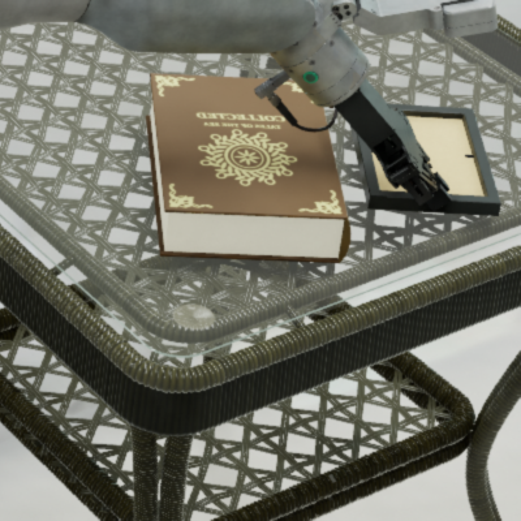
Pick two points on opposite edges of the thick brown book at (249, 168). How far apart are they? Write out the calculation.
Real size ≈ 16.5 cm
Edge pixels: (151, 164), (338, 172)
Size in the image = sqrt((338 - 151)^2 + (172 - 164)^2) = 187 px
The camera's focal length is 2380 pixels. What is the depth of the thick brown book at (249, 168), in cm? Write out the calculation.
Distance from the camera = focal length * real size / size in the image = 2380 * 16.5 / 187 = 210.0 cm
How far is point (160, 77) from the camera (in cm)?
208.5
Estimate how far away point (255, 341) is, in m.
2.422
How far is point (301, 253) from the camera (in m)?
1.947
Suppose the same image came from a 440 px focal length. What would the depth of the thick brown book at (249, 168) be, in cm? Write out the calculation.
Distance from the camera = focal length * real size / size in the image = 440 * 16.5 / 187 = 38.8 cm
